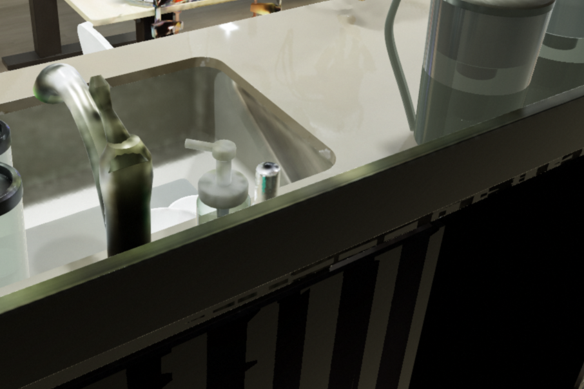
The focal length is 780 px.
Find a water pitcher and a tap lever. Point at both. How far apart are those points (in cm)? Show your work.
Water pitcher: at (476, 75), depth ~ 104.8 cm
Tap lever: at (113, 127), depth ~ 81.1 cm
Gap across the image ~ 44.2 cm
Depth gap = 104.8 - 81.1 = 23.7 cm
Total distance = sqrt(gap across the image**2 + depth gap**2) = sqrt(44.2**2 + 23.7**2) = 50.2 cm
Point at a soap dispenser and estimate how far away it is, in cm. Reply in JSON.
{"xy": [215, 183], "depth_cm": 86.3}
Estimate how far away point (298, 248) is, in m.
0.906
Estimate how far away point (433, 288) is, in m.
1.171
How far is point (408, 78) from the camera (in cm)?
135.4
